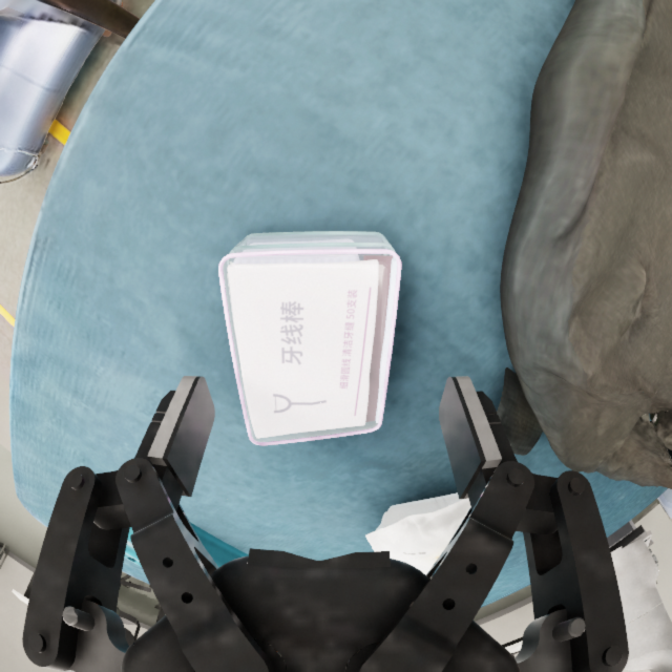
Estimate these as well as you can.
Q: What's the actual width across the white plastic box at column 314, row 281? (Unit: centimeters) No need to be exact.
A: 6 centimeters
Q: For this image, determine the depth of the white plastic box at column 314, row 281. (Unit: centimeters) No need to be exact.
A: 11 centimeters
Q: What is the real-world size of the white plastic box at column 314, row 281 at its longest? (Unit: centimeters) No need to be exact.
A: 9 centimeters
